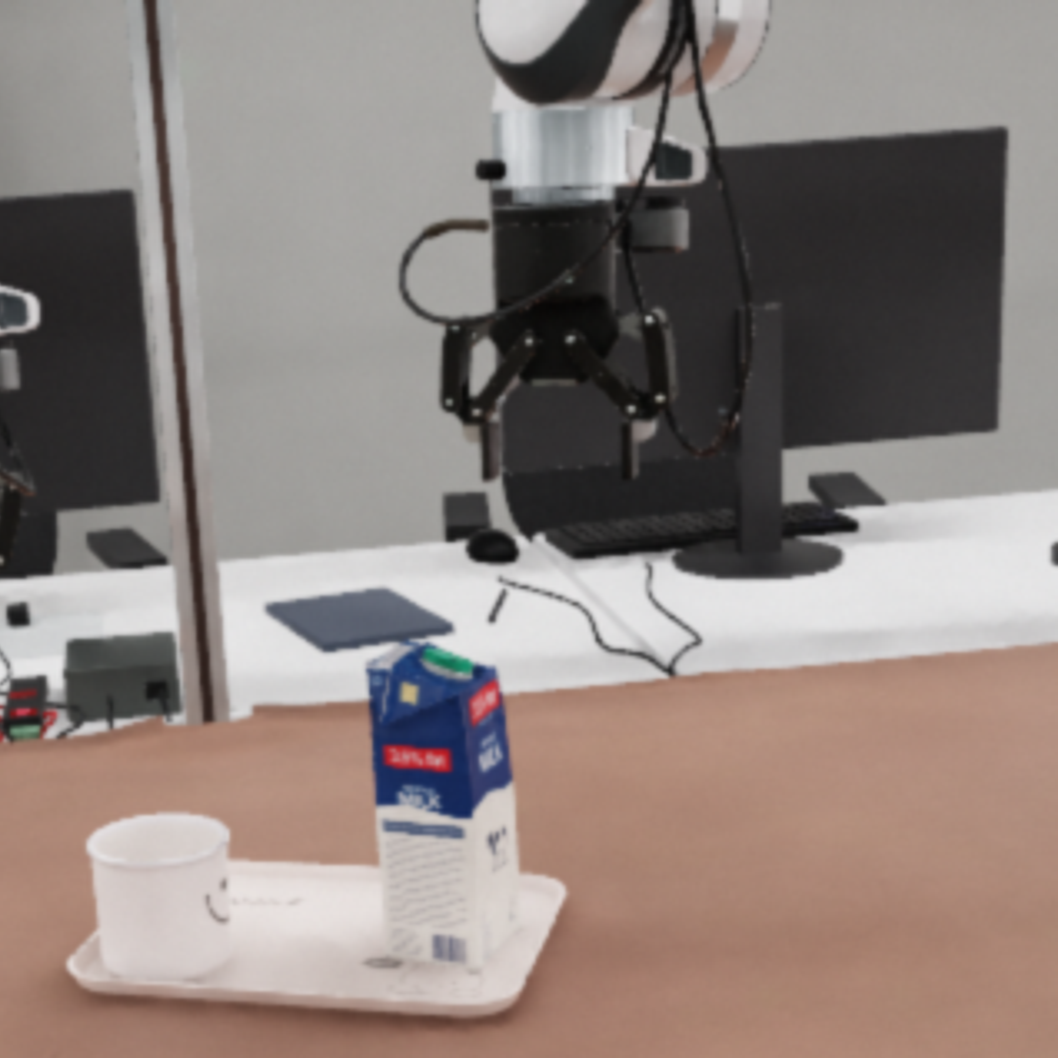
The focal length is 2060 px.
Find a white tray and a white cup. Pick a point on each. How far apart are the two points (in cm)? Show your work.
White tray: at (287, 939), depth ≈ 141.7 cm
White cup: at (154, 899), depth ≈ 133.4 cm
Difference in the image plane ≈ 9.2 cm
Depth difference = 141.7 - 133.4 = 8.3 cm
Straight-line distance = √(difference in the image plane² + depth difference²) = √(9.2² + 8.3²) = 12.4 cm
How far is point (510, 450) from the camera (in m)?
2.388
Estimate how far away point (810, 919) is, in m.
1.401
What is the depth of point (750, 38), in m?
1.170
